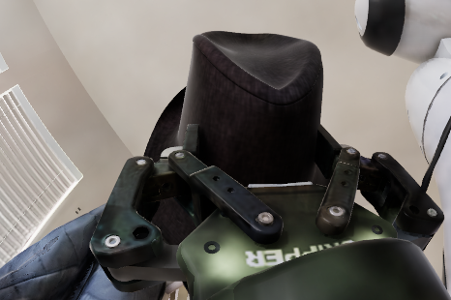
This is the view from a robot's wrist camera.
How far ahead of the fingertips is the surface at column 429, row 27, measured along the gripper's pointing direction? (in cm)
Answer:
Still 3.6 cm.
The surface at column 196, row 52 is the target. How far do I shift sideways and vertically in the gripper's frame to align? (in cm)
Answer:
It's 4.0 cm to the left and 5.3 cm up in the gripper's frame.
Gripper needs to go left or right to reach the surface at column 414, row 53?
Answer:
right
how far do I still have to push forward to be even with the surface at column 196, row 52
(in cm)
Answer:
Close to 1.9 cm.
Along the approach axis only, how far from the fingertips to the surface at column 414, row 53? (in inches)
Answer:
Estimated 2.2 in.
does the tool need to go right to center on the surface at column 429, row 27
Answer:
Yes.
